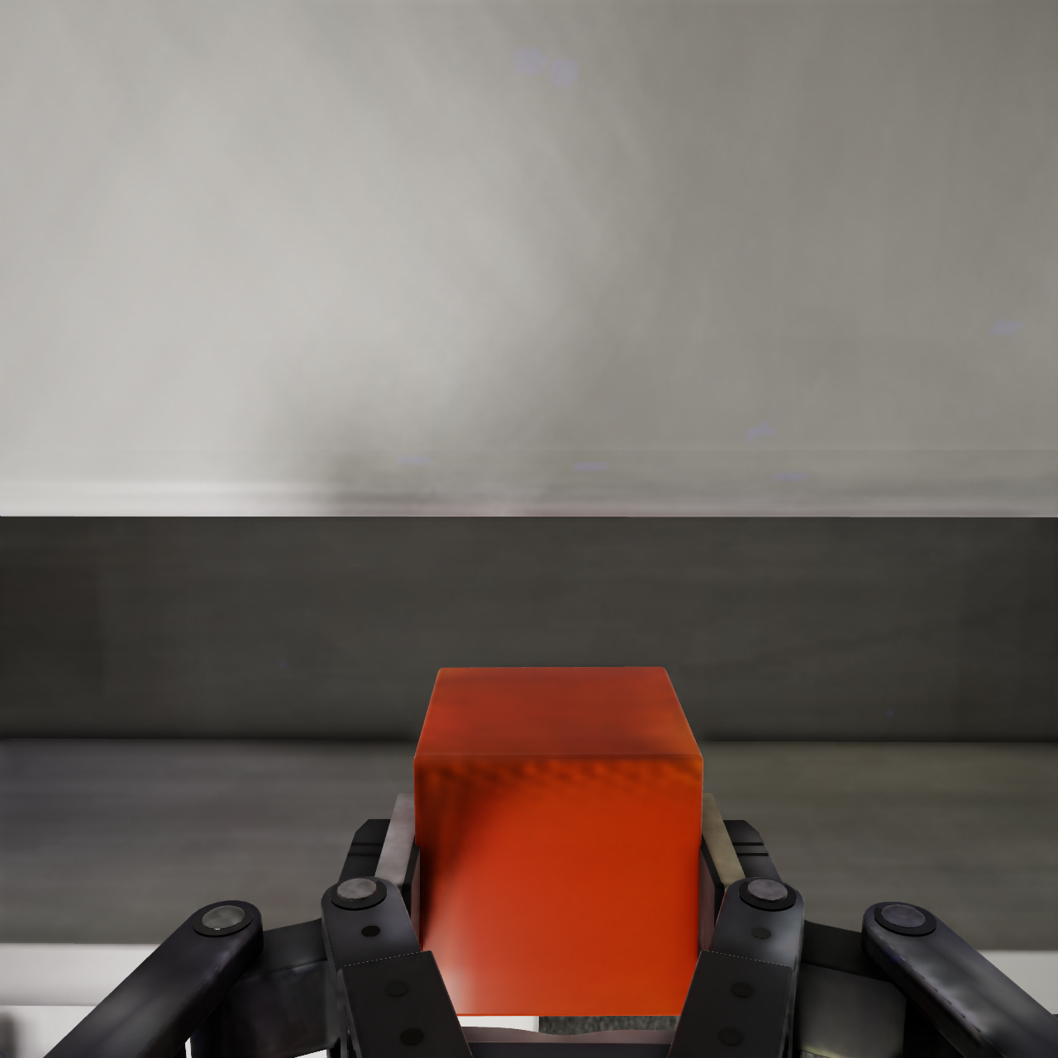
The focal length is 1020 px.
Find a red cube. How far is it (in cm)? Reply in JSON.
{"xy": [502, 826], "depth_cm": 17.5}
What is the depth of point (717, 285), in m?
0.157
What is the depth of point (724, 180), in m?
0.154
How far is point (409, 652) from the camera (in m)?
0.372
